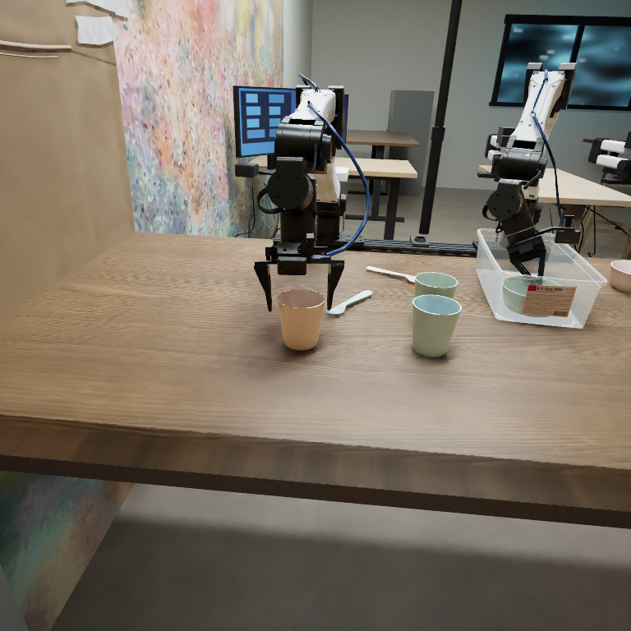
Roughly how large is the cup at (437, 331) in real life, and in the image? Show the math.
Actual size ≈ 10.3 cm
Edge pixels: (437, 295), (437, 356)
Size in pixels = 356 - 295 = 61 px
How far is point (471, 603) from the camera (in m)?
1.127
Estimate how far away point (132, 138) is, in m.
1.273
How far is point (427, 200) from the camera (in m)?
1.160
